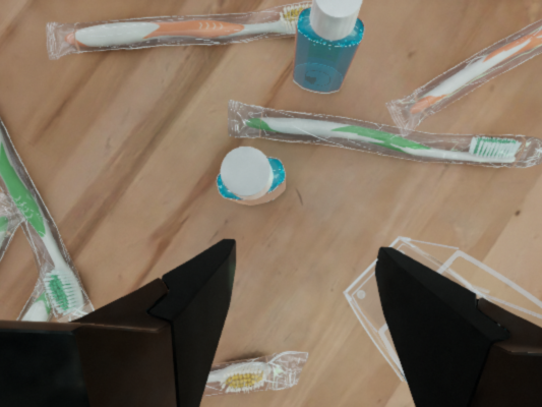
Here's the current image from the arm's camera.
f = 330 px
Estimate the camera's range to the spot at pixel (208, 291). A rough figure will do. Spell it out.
eight centimetres
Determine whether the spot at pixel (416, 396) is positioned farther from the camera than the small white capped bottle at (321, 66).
no
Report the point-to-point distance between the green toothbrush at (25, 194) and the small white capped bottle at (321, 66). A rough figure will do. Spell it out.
twenty-one centimetres
